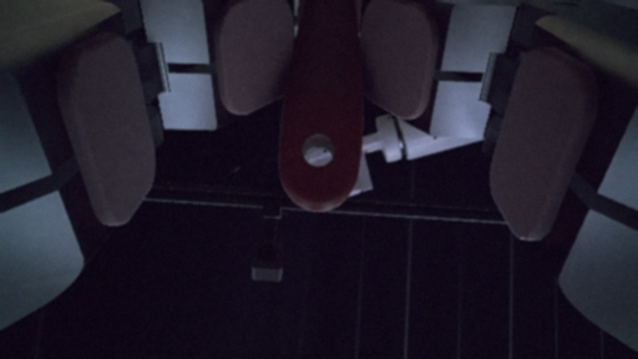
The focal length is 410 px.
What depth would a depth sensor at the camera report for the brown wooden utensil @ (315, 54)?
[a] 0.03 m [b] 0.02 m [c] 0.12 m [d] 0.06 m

[c] 0.12 m

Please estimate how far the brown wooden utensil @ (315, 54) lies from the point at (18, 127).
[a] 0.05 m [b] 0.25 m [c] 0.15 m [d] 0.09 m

[d] 0.09 m

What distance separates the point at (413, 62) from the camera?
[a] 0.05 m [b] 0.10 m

[b] 0.10 m

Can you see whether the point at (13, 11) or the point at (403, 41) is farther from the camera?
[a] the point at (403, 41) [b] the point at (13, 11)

[a] the point at (403, 41)

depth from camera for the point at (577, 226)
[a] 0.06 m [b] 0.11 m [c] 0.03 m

[a] 0.06 m

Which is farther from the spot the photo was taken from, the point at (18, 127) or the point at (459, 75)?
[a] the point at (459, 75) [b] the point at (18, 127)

[a] the point at (459, 75)

